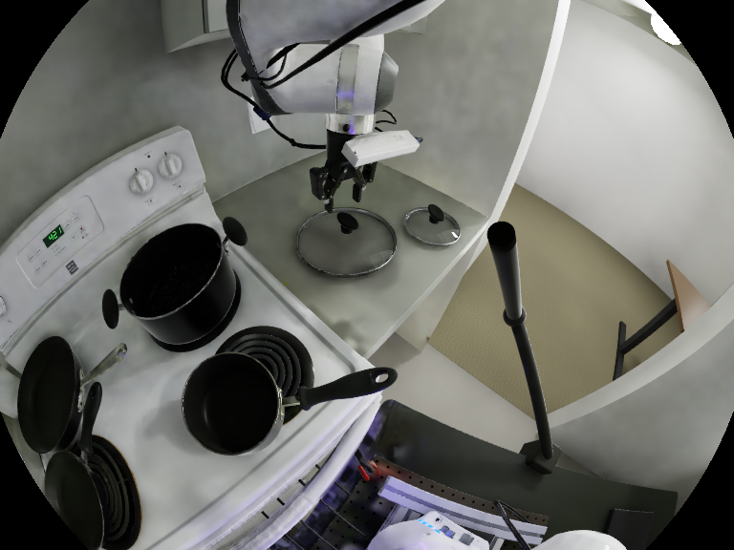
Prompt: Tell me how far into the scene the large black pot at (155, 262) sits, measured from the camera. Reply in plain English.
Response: 45.5 centimeters, roughly.

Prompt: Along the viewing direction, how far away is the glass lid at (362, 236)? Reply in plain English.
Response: Looks like 58.1 centimeters.

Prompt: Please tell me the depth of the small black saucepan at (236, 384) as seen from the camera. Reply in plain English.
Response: Approximately 37.3 centimeters.

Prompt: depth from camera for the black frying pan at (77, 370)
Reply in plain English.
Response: 28.4 centimeters.

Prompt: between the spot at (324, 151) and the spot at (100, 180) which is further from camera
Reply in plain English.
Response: I'd go with the spot at (324, 151).

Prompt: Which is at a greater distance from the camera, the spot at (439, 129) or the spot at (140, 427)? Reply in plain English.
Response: The spot at (439, 129) is further away.

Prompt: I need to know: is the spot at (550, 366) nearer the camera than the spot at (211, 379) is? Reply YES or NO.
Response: NO

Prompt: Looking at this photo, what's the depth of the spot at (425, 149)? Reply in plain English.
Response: The camera is 73.2 centimeters from the spot at (425, 149).

